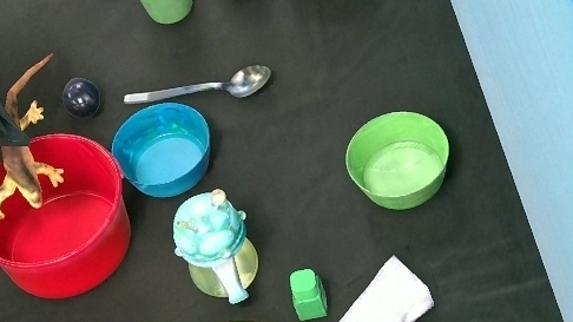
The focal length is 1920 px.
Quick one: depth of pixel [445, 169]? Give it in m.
~2.12m.
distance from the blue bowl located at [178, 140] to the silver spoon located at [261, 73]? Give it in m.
~0.13m.
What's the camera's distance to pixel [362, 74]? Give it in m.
~2.26m.
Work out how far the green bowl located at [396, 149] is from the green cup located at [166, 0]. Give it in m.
~0.35m.
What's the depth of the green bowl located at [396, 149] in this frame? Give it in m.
~2.19m.
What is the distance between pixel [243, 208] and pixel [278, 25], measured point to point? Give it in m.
~0.27m.
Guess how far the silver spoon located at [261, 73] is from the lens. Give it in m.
~2.28m.
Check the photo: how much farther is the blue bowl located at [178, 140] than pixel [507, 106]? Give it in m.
~0.70m.
